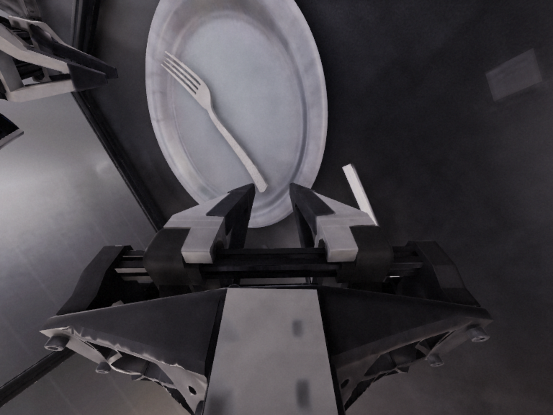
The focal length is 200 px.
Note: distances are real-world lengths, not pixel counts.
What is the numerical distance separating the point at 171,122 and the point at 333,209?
293 millimetres

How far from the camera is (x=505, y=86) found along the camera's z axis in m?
0.122

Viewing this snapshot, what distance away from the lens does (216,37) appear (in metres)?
0.210

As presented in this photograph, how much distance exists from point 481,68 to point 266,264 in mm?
173

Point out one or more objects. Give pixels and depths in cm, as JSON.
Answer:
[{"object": "white fork", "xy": [258, 177], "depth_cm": 24.5}]

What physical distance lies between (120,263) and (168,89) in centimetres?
27.3

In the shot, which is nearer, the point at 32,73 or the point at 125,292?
the point at 125,292

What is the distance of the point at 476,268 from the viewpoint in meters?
0.166

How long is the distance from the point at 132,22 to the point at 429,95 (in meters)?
0.360

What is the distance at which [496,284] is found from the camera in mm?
163

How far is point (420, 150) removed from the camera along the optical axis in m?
0.156

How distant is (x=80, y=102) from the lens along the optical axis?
40.0cm

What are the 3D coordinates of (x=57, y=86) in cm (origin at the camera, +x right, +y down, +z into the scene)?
(-22.6, -12.5, 21.1)

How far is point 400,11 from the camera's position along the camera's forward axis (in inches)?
5.23

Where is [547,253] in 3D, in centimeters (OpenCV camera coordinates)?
(18.6, 3.1, 14.0)

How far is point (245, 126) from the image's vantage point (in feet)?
0.768

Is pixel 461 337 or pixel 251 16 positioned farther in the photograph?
pixel 251 16

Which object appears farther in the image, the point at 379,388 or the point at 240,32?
the point at 379,388
